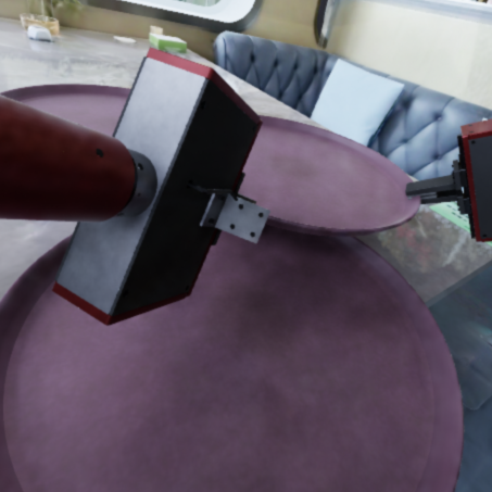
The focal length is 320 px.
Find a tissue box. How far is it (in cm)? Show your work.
Pixel: (160, 43)
Edges: (149, 40), (186, 46)
Apparent size = sqrt((186 - 149)^2 + (46 - 40)^2) = 37 px
Actual size ≈ 14.3 cm
Distance from the camera = focal length * actual size / apparent size = 320 * 14.3 / 37 = 123.7 cm
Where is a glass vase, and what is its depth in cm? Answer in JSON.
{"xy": [42, 3], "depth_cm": 107.9}
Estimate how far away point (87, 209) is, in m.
0.136
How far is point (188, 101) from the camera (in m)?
0.172
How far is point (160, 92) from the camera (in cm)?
17.6
